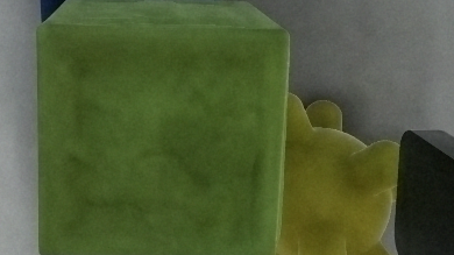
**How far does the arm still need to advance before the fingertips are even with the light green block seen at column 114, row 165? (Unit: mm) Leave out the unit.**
20

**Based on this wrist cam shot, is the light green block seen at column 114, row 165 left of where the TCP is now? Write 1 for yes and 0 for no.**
1

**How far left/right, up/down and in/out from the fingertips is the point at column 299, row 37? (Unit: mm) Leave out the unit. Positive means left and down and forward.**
(-51, -8, 130)

